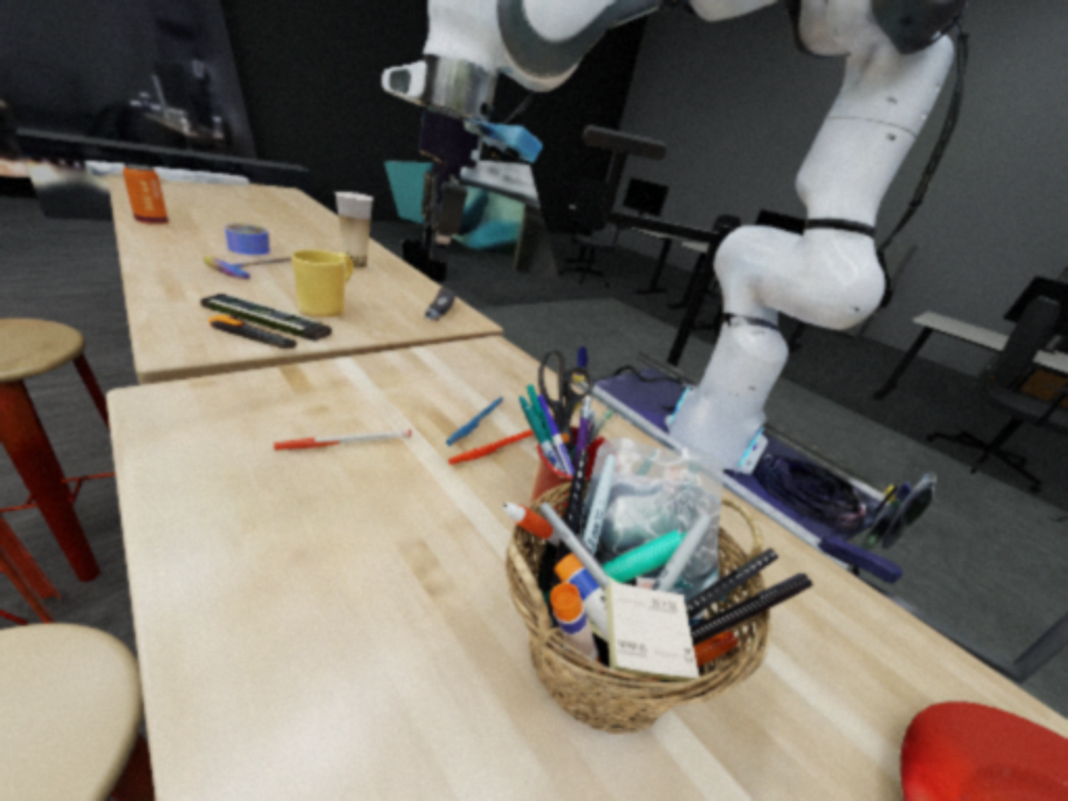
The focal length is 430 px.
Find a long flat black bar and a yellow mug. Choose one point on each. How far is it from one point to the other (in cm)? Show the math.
Long flat black bar: pixel (230, 305), depth ≈ 72.1 cm
Yellow mug: pixel (316, 297), depth ≈ 76.8 cm
Offset across the image ≈ 12.3 cm
Depth offset = 76.8 - 72.1 = 4.7 cm
Total distance = sqrt(offset across the image^2 + depth offset^2) = sqrt(12.3^2 + 4.7^2) = 13.2 cm
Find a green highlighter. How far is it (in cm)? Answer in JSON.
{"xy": [643, 560], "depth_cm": 30.3}
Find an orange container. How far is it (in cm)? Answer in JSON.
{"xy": [144, 192], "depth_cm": 100.9}
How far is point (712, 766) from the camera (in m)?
0.300
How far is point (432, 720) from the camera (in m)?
0.291
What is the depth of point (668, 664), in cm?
24.2
